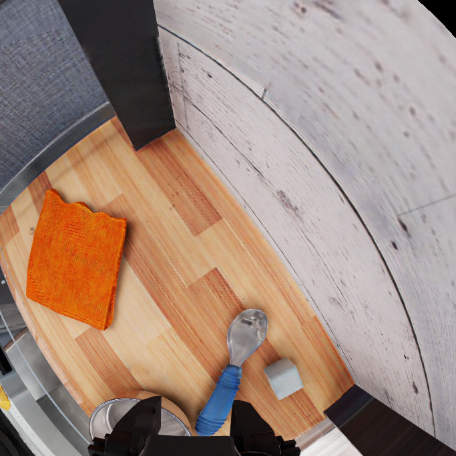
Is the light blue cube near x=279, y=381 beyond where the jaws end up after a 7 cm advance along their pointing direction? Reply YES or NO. NO
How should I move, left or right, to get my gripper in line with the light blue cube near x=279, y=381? right
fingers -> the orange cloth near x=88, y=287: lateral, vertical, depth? 9.6 cm left / 7.8 cm up / 6.3 cm forward
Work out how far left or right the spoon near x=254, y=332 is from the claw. 5.0 cm right
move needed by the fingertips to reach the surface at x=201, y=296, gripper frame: 0.4 cm right / 7.2 cm up / 6.9 cm forward
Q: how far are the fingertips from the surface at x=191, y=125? 21.7 cm
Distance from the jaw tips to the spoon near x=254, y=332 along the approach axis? 6.6 cm
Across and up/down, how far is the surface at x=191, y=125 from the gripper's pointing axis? 0.4 cm left / 21.4 cm up
